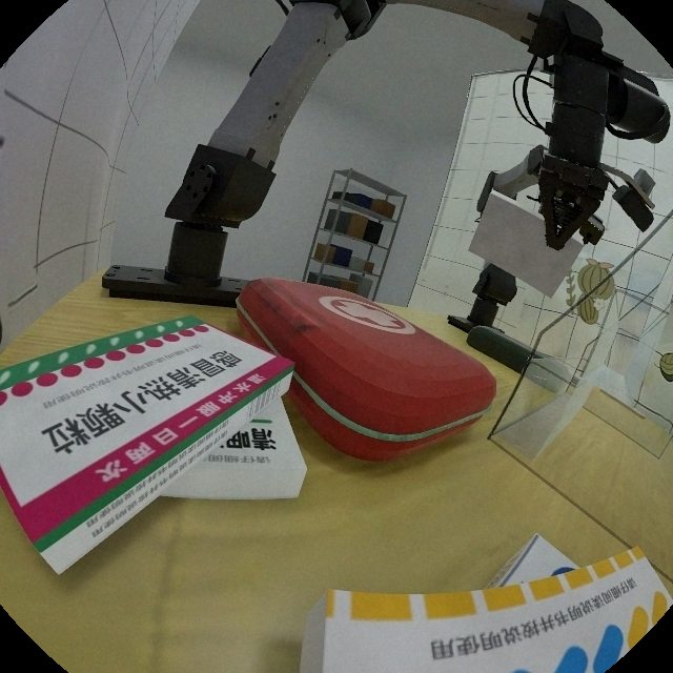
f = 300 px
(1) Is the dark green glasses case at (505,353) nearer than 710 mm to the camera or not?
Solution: Yep.
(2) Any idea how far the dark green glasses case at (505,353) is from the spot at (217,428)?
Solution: Approximately 450 mm.
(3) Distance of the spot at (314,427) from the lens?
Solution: Approximately 145 mm.
